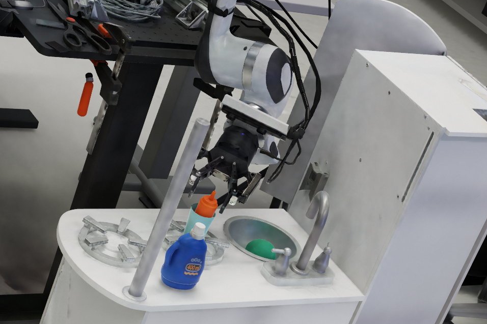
If I'm looking through this camera, how far away is the gray faucet spout? Use metres. Just the number.
2.84

Check whether the width of the blue detergent bottle near column 184, row 250 is under 0.04 m. True or false?
false

What is the depth value of the coiled grey cable near column 110, row 8? Use metres. Just the number.
2.91

